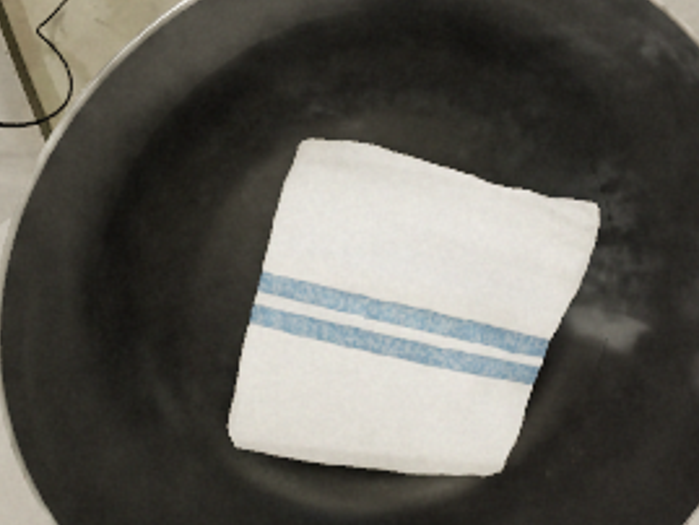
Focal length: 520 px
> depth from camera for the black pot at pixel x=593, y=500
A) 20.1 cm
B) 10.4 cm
A
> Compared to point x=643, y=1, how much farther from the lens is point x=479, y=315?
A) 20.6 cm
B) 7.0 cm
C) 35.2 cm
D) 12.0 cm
D
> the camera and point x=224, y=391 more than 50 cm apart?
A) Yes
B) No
B
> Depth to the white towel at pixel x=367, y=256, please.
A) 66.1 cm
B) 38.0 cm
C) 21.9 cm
C
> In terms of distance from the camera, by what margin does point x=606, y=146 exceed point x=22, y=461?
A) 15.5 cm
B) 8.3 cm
B
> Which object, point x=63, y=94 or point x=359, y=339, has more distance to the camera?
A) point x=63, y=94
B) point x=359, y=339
A
